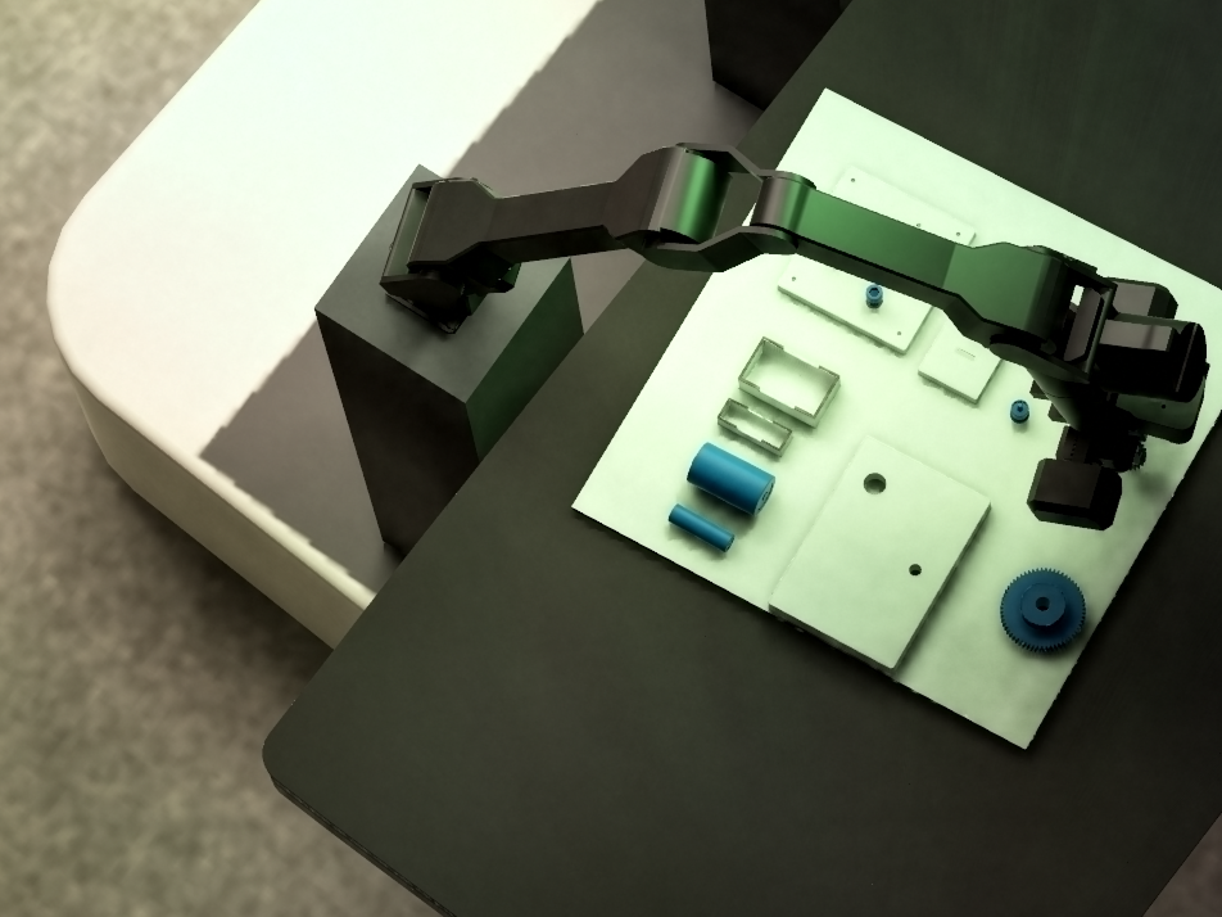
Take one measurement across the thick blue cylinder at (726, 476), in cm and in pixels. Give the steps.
Actual size ~ 6.5 cm
Edge pixels: (693, 459), (768, 498)
Size in pixels = sqrt((768 - 693)**2 + (498 - 459)**2) = 85 px
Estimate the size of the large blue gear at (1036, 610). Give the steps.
Actual size ~ 6.2 cm
Edge pixels: (1000, 610), (1085, 610)
Size in pixels = 1085 - 1000 = 85 px
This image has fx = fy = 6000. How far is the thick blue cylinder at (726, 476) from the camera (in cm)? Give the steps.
Depth = focal length * actual size / size in pixels = 6000 * 6.5 / 85 = 458.8 cm
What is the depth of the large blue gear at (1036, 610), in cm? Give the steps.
Depth = focal length * actual size / size in pixels = 6000 * 6.2 / 85 = 437.6 cm
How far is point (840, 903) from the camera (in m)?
4.353
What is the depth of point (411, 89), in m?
5.211
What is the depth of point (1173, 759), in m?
4.365
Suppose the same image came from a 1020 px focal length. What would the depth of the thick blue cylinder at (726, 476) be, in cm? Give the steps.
Depth = focal length * actual size / size in pixels = 1020 * 6.5 / 85 = 78.0 cm
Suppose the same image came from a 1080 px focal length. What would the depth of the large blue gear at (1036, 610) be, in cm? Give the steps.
Depth = focal length * actual size / size in pixels = 1080 * 6.2 / 85 = 78.8 cm
